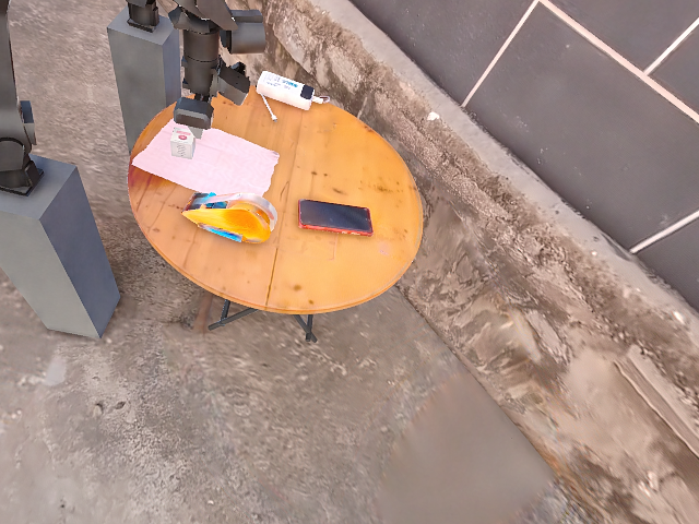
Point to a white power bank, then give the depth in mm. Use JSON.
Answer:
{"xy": [279, 86], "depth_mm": 1018}

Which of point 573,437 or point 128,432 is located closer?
point 128,432

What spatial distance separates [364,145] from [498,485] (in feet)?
3.621

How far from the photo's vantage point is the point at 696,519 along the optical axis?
3.419ft

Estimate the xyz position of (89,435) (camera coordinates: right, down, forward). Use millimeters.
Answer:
(-661, 438, 958)

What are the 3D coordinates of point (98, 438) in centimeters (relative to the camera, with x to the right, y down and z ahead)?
(-63.7, 44.7, 96.1)

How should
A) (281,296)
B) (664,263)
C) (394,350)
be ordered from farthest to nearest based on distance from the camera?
1. (394,350)
2. (664,263)
3. (281,296)

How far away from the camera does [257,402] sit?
1.142m

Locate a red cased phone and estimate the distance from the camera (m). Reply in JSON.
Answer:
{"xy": [356, 215], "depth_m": 0.883}

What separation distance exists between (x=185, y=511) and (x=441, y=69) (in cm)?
140.7

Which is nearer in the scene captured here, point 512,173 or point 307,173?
point 307,173

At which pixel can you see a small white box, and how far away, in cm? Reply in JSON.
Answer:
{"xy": [184, 150], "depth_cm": 80.8}

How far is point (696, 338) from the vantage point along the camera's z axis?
0.949 m

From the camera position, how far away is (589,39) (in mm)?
924

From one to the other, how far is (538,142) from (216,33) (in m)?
0.857

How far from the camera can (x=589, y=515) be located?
1264 millimetres

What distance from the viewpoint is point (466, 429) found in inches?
51.00

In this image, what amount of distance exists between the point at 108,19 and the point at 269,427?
2088 millimetres

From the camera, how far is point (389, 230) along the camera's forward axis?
35.73 inches

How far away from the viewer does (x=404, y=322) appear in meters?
1.451
